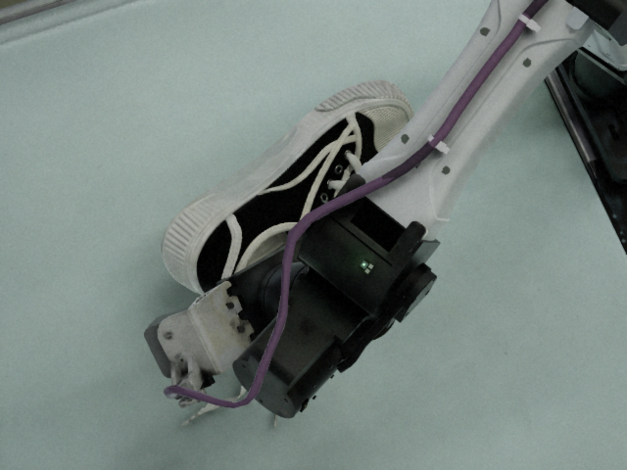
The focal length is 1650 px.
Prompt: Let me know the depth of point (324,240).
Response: 109.2 centimetres

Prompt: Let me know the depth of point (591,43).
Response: 129.2 centimetres

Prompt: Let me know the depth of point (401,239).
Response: 107.6 centimetres

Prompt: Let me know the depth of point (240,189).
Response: 134.2 centimetres

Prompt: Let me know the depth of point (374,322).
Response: 115.8 centimetres

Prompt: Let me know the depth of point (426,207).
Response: 107.3 centimetres

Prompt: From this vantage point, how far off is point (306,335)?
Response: 111.7 centimetres

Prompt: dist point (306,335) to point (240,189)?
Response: 25.4 centimetres

